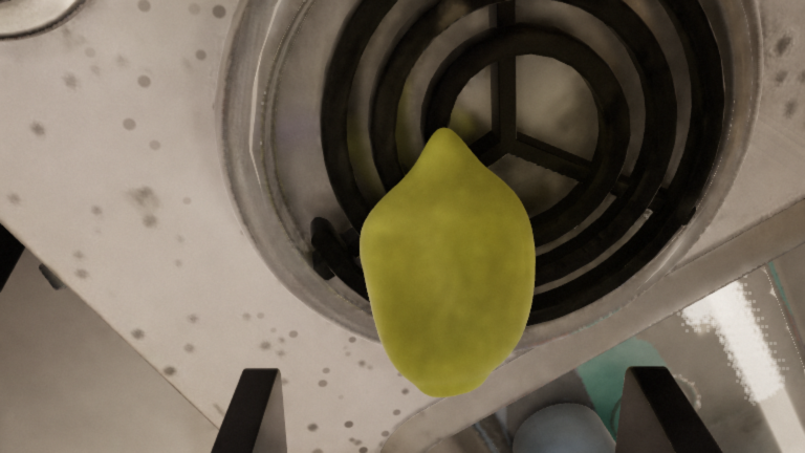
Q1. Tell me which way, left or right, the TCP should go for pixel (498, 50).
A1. To reach pixel (498, 50), the hand has to go right.

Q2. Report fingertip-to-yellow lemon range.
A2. The distance separating the yellow lemon from the fingertips is 2.8cm.

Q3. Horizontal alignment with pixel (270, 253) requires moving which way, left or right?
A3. Measured against the claw, pixel (270, 253) lies left.

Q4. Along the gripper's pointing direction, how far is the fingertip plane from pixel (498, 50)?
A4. In the pointing direction, the distance still to close between the jaws and pixel (498, 50) is 3.8cm.

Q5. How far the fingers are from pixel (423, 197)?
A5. The gap from the gripper tips to pixel (423, 197) is around 4.1cm.

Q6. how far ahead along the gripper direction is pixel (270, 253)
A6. Counting only the direction the gripper points, pixel (270, 253) is ahead of the jaw tips by 4.4cm.

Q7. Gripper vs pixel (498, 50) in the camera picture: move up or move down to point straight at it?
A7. In image space, the end effector points at pixel (498, 50) after moving up.

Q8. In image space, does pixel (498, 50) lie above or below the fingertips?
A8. Pixel (498, 50) appears above the fingertips in the 2D image.

